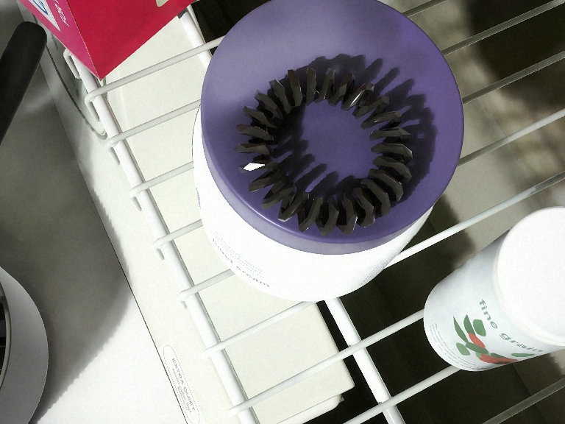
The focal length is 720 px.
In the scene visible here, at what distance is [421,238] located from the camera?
3.306 ft

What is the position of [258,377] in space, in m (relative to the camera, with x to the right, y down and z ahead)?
(-0.017, 0.120, 0.517)

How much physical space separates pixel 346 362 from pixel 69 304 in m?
0.979

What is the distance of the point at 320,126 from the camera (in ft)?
0.737

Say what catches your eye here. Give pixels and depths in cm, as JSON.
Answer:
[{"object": "coiled hair tie", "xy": [286, 104], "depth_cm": 21.3}]

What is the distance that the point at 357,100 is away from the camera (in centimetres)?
21.4

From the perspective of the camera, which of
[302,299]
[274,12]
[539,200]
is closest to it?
[274,12]

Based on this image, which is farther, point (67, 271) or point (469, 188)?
point (469, 188)

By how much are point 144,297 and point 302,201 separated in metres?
0.409

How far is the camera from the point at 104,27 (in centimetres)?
29.1

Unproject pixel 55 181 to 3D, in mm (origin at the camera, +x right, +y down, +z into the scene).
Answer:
(-199, -27, 629)

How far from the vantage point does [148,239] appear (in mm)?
554

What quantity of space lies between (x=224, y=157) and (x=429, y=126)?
65 millimetres

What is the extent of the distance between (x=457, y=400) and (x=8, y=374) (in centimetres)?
88.2

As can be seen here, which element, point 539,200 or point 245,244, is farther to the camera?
point 539,200

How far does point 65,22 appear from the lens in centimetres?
28.7

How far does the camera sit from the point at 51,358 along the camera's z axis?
1.923 ft

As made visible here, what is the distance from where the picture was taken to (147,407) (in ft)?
1.897
